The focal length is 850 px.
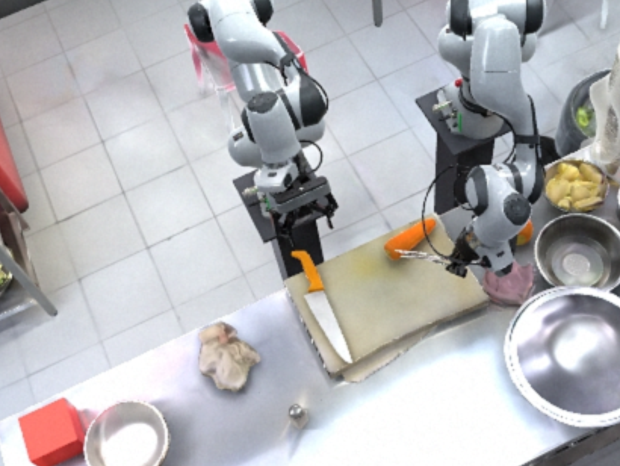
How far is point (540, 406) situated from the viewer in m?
1.994

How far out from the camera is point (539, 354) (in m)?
2.031

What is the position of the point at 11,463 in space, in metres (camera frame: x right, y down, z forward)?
(-0.764, 0.590, 2.185)

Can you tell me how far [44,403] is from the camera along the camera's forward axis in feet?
7.401

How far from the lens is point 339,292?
2.280 meters

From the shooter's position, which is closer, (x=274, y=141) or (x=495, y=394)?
(x=274, y=141)

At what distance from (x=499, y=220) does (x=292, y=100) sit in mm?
519

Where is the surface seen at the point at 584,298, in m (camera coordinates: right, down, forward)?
(0.672, 0.161, 2.098)

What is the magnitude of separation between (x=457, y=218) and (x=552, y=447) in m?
0.668

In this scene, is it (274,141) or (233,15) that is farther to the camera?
(233,15)

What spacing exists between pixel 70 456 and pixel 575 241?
143.0 centimetres

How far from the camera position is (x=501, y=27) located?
5.973ft

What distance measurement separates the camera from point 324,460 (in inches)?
82.82

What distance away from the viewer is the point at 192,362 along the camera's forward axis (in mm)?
2268

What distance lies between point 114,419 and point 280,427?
1.392ft

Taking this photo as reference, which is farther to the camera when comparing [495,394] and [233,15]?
[495,394]

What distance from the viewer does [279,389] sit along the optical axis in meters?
2.205
